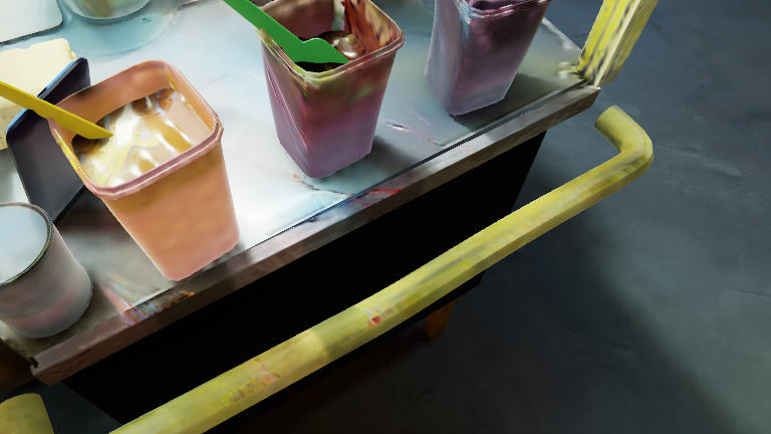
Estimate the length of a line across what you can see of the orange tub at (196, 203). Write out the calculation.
True size ≈ 16.8 cm
Opposite edges: (104, 79), (221, 255)
Size in pixels = √((221 - 104)² + (255 - 79)²) = 211 px
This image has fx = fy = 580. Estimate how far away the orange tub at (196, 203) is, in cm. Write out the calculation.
Depth = focal length · true size / size in pixels = 580 · 16.8 / 211 = 46.2 cm
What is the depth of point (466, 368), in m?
1.320
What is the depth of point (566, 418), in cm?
127.2
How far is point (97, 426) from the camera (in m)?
1.211
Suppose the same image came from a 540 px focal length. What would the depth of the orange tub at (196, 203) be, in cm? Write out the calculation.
Depth = focal length · true size / size in pixels = 540 · 16.8 / 211 = 43.0 cm
